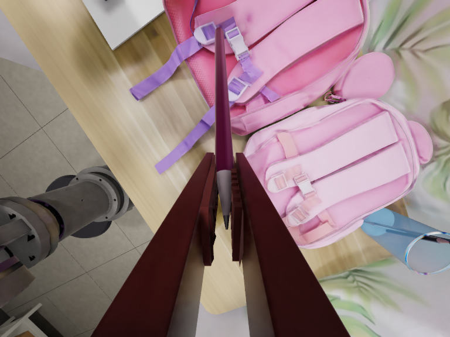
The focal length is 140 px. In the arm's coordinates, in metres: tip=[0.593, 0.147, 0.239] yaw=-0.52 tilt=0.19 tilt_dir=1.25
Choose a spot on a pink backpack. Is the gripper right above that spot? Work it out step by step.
Pink backpack: pixel (337, 151)
Going straight down, the gripper lands at: (229, 145)
Offset right in the picture ~ 0.208 m
Offset up in the picture ~ -0.007 m
Picture right, in the arm's axes = (cos(yaw), sin(yaw)) = (cos(-0.52), sin(-0.52)) = (0.868, -0.497)
Picture up, in the arm's axes = (-sin(yaw), cos(yaw)) = (0.497, 0.868)
Move = offset right * picture right + offset up * picture up = 0.208 * (0.868, -0.497) + (-0.007) * (0.497, 0.868) = (0.177, -0.109) m
Target = tip + move = (0.593, 0.147) + (0.177, -0.109) = (0.770, 0.038) m
Distance to move = sqrt(0.177**2 + (-0.109)**2) = 0.208 m
Lined up (within 0.02 m)? 0.208 >= 0.02, so no
